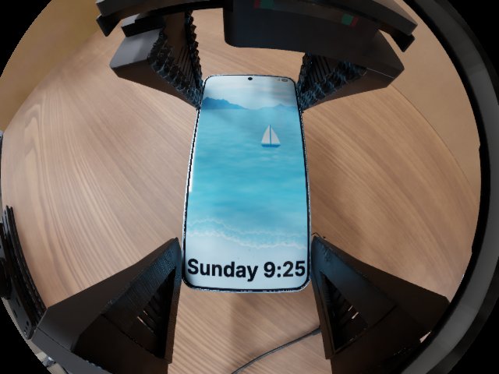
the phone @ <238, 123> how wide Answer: 7.0 centimetres
